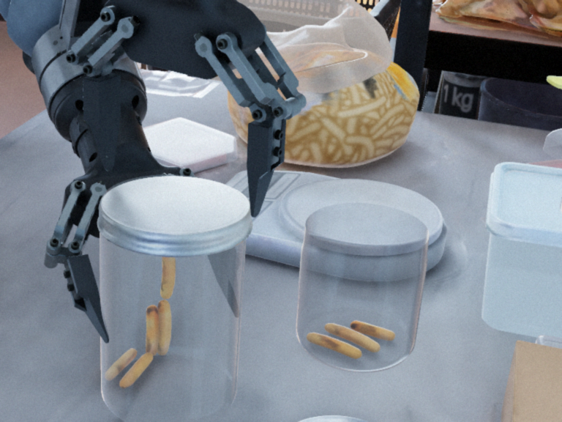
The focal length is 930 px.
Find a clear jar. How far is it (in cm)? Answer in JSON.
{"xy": [352, 283], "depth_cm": 62.1}
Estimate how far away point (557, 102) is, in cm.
169.5
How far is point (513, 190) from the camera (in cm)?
74.6
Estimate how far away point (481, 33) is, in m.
1.18
